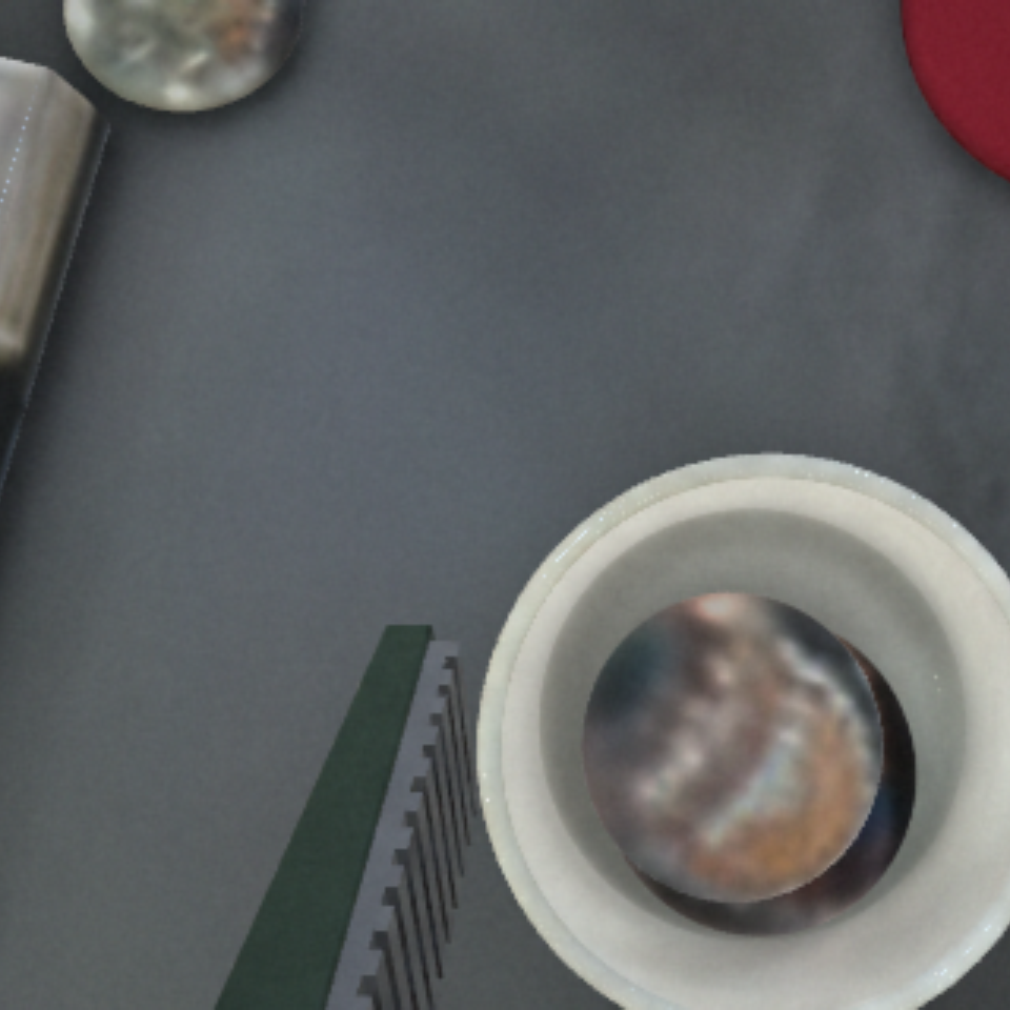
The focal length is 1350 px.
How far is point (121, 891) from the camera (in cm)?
26.5
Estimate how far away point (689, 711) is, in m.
0.247
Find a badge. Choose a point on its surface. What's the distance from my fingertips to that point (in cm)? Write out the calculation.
Where the fingertips would meet: pixel (790, 686), depth ≈ 14.5 cm
Badge: pixel (762, 714), depth ≈ 24.9 cm
Ahead = object depth − fingertip depth = 24.9 − 14.5 = 10.4 cm
Right of the fingertips ≈ 0.1 cm
Down from the fingertips ≈ 1.9 cm
Total distance = √(ahead² + right² + down²) = √(10.4² + 0.1² + 1.9²) = 10.6 cm
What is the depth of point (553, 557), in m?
0.184
